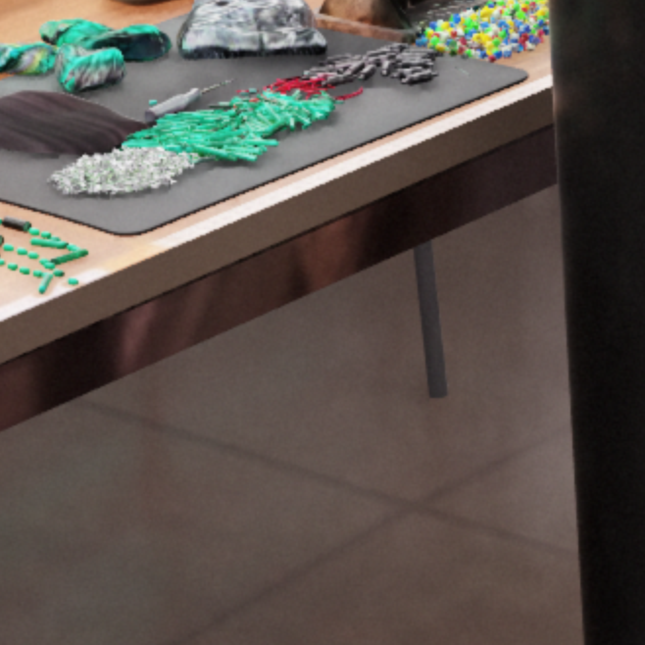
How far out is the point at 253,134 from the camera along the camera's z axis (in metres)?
2.515

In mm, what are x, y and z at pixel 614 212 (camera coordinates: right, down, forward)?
(176, -66, 2473)

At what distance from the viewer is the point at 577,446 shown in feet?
8.426

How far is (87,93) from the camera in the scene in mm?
2648

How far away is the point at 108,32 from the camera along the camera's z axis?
8.937 ft

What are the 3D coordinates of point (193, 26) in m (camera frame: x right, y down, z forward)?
(-0.085, -0.194, 2.692)

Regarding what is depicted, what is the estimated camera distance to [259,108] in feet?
8.407

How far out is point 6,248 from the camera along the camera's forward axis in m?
2.379

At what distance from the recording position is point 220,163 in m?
2.493

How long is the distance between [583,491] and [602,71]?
0.940 feet

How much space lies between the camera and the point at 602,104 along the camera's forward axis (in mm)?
2451

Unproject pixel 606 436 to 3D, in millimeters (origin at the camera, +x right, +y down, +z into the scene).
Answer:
(175, 70, 2534)

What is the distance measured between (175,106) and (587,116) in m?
0.281

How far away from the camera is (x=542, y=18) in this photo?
2.714m
